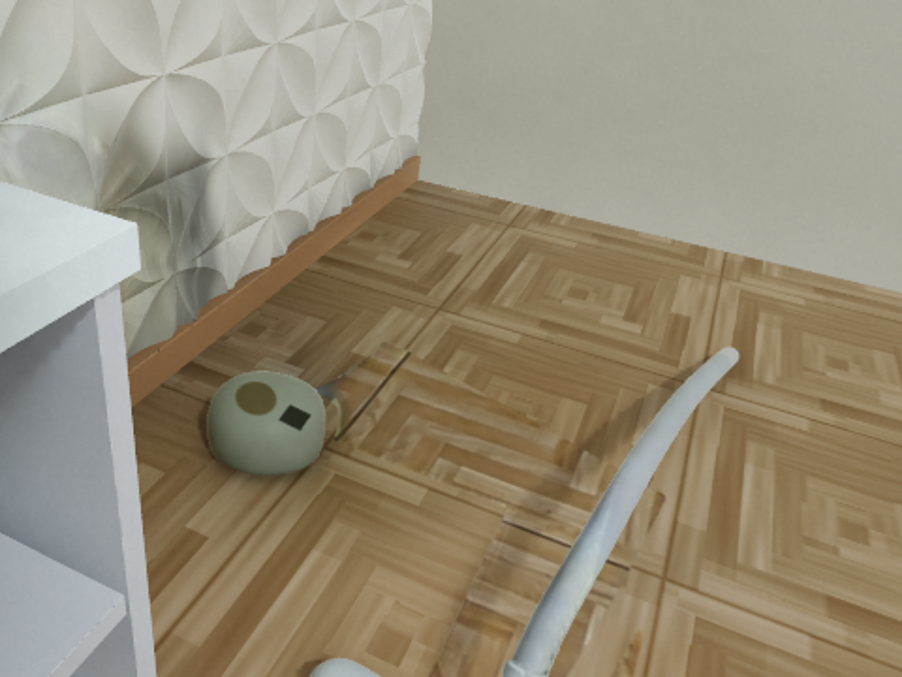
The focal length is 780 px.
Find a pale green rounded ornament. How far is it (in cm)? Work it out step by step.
Pixel: (286, 437)
Opposite edges: (206, 423), (325, 423)
Size in pixels = 325 − 206 = 119 px
True size ≈ 15.5 cm
Depth = focal length × true size ÷ size in pixels = 780 × 15.5 ÷ 119 = 101.6 cm
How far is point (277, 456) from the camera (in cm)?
99.5
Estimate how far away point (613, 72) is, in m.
1.66
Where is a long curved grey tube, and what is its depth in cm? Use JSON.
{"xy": [684, 399], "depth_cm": 100.3}
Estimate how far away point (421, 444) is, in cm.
109.2
